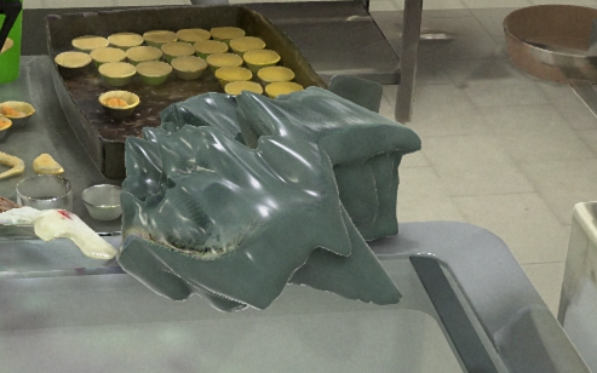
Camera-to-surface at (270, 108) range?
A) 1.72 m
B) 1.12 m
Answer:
A
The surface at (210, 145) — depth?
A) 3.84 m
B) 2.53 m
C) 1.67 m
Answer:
C
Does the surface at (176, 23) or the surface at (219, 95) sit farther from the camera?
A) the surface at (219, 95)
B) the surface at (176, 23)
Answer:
B
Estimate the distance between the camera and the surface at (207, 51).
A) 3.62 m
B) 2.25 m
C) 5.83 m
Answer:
B
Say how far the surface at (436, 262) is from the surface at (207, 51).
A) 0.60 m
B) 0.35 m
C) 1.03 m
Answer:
A
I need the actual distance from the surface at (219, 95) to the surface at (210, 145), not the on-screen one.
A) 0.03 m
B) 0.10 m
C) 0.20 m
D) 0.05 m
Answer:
C
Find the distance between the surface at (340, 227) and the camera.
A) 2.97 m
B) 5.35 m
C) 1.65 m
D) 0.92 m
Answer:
C
